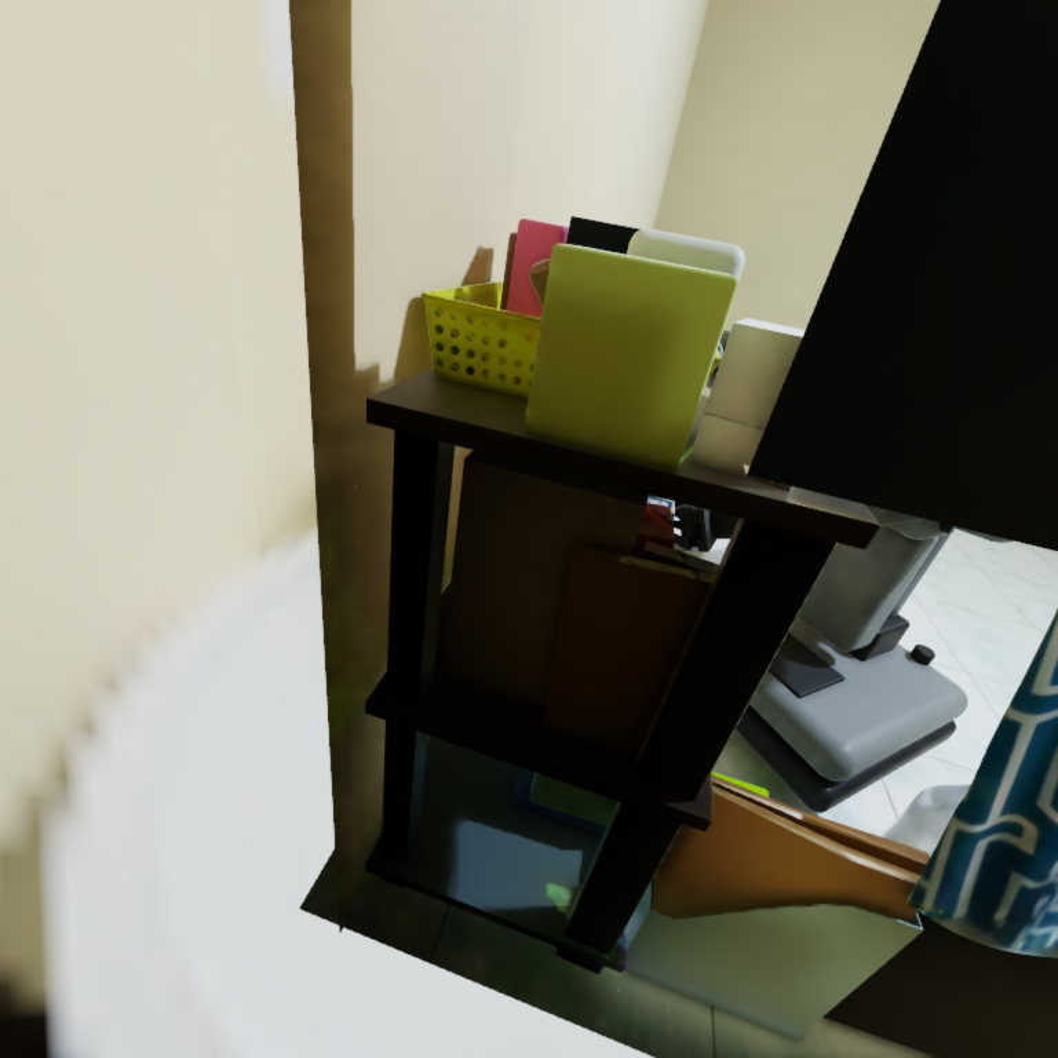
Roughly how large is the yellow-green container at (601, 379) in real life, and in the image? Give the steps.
Real size: about 12.9 cm
Edge pixels: (608, 453), (646, 259)
Apparent size = sqrt((646 - 608)^2 + (453 - 259)^2) = 198 px
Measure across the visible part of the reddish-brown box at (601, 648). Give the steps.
Real size: about 11.8 cm
Edge pixels: (557, 639), (676, 665)
Apparent size = sqrt((676 - 557)^2 + (665 - 639)^2) = 122 px
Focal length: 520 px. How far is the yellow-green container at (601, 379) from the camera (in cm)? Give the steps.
Depth = focal length * real size / apparent size = 520 * 12.9 / 198 = 33.9 cm
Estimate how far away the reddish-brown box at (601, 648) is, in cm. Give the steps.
Depth = focal length * real size / apparent size = 520 * 11.8 / 122 = 50.3 cm
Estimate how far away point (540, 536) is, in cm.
50.5
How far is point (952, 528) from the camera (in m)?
0.856
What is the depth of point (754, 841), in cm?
59.8
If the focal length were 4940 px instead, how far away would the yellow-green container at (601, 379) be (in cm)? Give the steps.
Depth = focal length * real size / apparent size = 4940 * 12.9 / 198 = 321.8 cm
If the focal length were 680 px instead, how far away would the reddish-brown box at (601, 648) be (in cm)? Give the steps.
Depth = focal length * real size / apparent size = 680 * 11.8 / 122 = 65.8 cm
